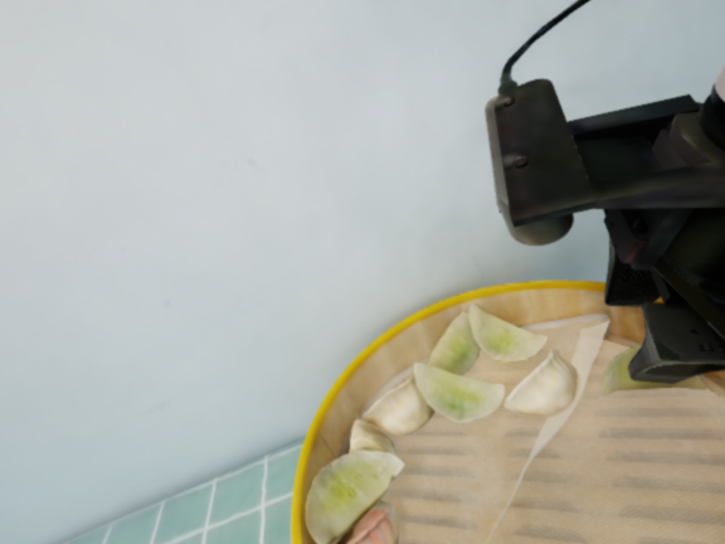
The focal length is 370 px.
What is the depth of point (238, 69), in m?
0.225
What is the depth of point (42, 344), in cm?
25.8
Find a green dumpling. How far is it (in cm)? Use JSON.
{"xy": [468, 407], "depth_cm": 24.1}
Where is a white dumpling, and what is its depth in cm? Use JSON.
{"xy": [394, 418], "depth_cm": 25.2}
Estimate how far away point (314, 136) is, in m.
0.246
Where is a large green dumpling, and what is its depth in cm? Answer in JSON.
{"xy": [327, 509], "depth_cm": 19.5}
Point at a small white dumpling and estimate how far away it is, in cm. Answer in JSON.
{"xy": [360, 435], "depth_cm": 23.5}
